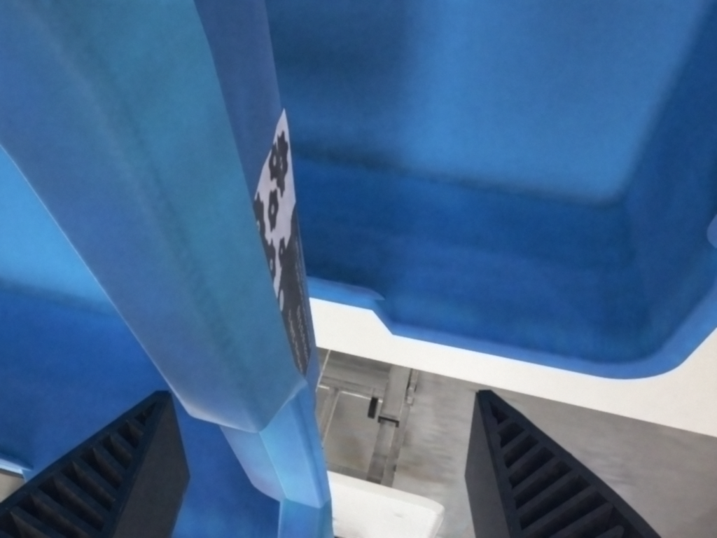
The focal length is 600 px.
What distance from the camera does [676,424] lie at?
0.425 meters

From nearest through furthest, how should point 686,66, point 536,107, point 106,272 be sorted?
point 106,272
point 686,66
point 536,107

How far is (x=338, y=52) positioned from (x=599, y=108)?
107 mm

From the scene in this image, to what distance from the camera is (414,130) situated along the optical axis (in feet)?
0.887

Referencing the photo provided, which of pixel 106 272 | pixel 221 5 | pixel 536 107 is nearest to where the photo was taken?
pixel 106 272

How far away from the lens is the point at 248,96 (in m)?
0.098

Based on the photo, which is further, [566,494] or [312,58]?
[312,58]

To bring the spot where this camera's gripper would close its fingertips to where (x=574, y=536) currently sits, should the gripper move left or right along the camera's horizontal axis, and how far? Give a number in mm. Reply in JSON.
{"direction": "right", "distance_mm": 41}

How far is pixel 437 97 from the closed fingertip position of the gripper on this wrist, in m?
0.163

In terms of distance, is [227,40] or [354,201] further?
[354,201]

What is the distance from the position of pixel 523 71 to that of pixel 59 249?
0.615 feet

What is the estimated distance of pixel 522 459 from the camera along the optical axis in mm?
106

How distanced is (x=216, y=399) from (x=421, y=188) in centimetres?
22.9

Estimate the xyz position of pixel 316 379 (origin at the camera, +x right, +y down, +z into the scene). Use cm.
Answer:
(-1.5, 4.0, 21.7)

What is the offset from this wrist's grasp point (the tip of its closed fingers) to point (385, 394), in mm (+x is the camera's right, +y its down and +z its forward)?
(59, 209, 1021)

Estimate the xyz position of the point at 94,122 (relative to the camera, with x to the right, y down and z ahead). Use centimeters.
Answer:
(-1.5, -0.9, 3.5)

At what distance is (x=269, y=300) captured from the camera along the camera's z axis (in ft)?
0.209

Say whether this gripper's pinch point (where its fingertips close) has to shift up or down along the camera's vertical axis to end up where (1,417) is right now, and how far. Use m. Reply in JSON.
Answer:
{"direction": "down", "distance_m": 0.026}

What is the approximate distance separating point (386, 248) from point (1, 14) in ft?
0.810

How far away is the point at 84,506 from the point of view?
0.099 metres

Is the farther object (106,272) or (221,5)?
(221,5)

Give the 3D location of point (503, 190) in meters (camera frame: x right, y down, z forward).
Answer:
(0.068, -0.037, 0.281)

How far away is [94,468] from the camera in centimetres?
11.0

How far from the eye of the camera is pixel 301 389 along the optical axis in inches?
3.63

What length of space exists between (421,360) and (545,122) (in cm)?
24.0

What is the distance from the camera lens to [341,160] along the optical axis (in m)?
0.295

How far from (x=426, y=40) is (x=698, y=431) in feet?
1.153
